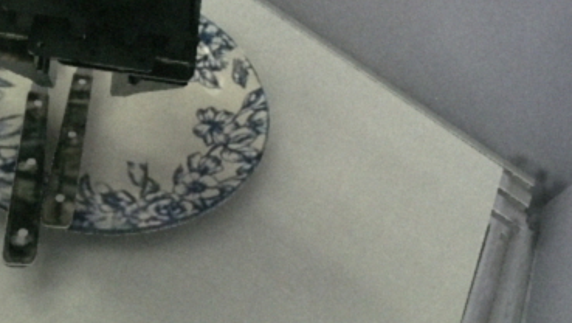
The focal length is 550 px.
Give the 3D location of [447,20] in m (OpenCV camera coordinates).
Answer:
(0.141, -0.123, 0.472)

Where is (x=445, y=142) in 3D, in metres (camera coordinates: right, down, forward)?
(0.142, -0.018, 0.486)

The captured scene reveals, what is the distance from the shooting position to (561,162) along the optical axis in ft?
1.651

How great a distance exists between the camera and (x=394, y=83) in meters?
0.536

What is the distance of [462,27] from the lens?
1.538ft

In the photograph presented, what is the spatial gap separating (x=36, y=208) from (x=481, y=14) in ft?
1.216

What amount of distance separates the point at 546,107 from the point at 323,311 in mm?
282

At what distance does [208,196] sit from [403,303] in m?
0.149

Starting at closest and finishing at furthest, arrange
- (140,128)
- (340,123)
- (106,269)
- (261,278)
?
(106,269), (261,278), (140,128), (340,123)

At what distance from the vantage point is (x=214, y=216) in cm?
35.7

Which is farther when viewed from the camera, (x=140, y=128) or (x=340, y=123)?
(x=340, y=123)

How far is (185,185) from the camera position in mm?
345

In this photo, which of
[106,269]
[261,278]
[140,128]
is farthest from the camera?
[140,128]

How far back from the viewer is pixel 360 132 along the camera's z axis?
1.489ft

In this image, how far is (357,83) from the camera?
491 millimetres

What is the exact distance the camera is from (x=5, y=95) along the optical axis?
0.349m

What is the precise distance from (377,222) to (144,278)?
0.172 m

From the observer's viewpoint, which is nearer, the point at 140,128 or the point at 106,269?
the point at 106,269

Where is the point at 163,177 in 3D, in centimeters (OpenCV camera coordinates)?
(-7.9, 1.0, 35.3)

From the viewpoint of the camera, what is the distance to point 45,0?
0.699ft

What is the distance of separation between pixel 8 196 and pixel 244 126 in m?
0.157

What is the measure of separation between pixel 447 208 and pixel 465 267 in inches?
1.98
